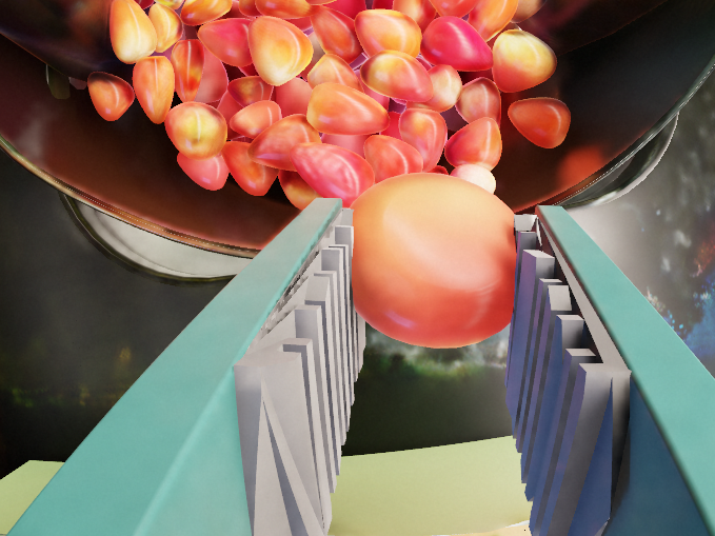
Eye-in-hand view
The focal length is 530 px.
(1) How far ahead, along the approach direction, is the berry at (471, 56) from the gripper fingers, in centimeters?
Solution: 15.2 cm
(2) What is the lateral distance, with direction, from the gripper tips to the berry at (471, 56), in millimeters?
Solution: 13 mm to the right
